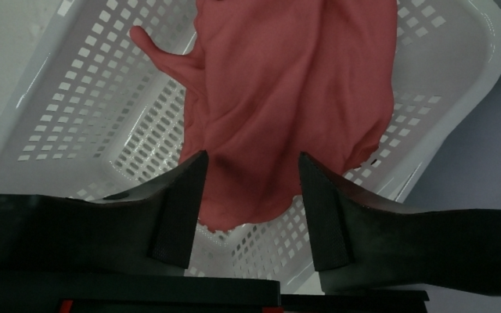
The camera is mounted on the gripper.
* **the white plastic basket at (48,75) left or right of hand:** left
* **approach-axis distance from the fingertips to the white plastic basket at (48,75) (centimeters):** 5.2
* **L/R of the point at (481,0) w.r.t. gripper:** right
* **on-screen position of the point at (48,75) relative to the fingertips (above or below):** above
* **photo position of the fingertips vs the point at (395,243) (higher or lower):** higher
